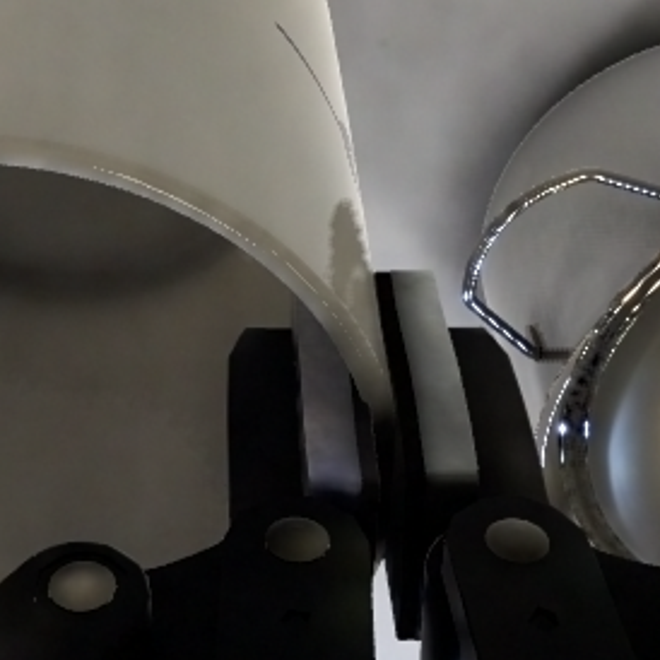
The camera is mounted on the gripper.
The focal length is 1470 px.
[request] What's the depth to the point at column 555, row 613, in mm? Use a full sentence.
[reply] The point at column 555, row 613 sits 120 mm from the camera.
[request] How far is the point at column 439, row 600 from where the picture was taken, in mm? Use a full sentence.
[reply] The range from the camera to the point at column 439, row 600 is 128 mm.
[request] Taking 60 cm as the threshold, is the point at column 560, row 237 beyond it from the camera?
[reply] Nope.
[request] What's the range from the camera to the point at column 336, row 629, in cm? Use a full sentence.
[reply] In this image, the depth of the point at column 336, row 629 is roughly 11.8 cm.
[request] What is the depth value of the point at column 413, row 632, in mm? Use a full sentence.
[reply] From the lens, the point at column 413, row 632 is about 145 mm away.
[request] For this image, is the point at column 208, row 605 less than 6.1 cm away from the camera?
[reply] Nope.
